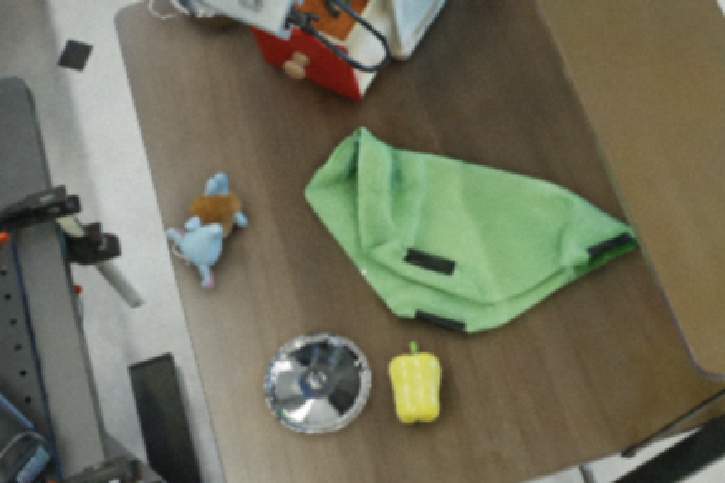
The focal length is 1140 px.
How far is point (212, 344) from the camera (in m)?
1.07
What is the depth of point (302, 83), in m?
1.17
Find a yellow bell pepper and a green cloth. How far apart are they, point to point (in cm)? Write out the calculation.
Yellow bell pepper: pixel (414, 399), depth ≈ 98.7 cm
Green cloth: pixel (399, 237), depth ≈ 107.6 cm
Difference across the image ≈ 14.6 cm
Depth difference = 107.6 − 98.7 = 8.9 cm
Distance = √(difference across the image² + depth difference²) = √(14.6² + 8.9²) = 17.1 cm
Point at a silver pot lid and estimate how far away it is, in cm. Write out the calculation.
Location: (313, 382)
Edge pixels: (264, 383), (370, 383)
Apparent size = 370 − 264 = 106 px
True size ≈ 9.7 cm
Distance from the camera = focal length × true size ÷ apparent size = 1140 × 9.7 ÷ 106 = 104.3 cm
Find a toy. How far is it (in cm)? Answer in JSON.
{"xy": [219, 200], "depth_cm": 108.8}
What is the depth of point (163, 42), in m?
1.21
